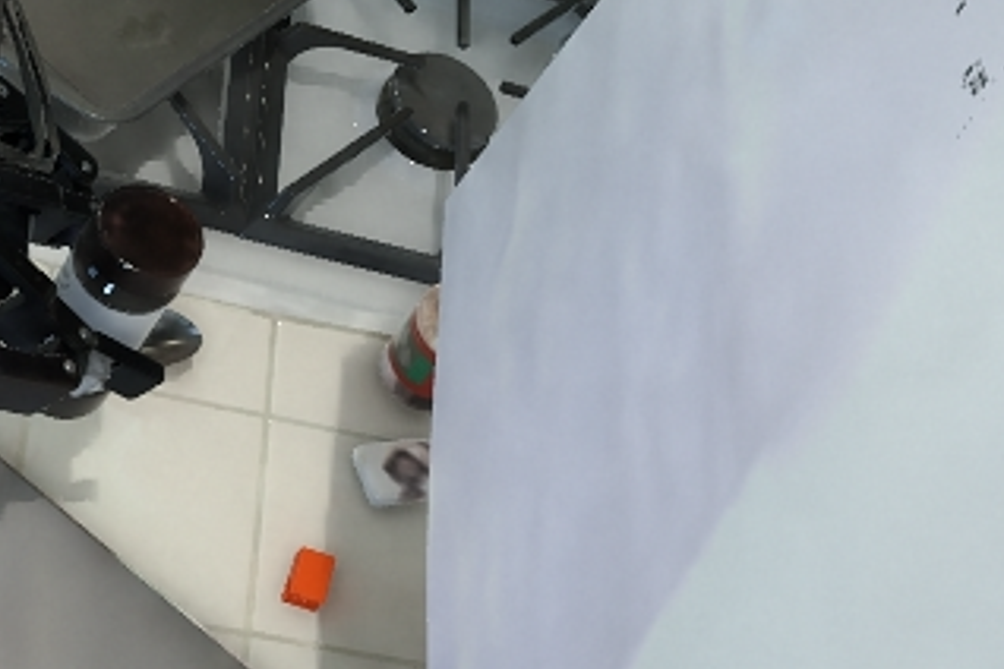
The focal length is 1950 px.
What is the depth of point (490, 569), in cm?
66.2
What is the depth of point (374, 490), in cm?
93.1
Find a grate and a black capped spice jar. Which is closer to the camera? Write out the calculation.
Grate: pixel (276, 219), depth ≈ 101.1 cm
Black capped spice jar: pixel (127, 310), depth ≈ 74.5 cm
Depths: 74.5 < 101.1
Closer: black capped spice jar
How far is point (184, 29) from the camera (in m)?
1.033
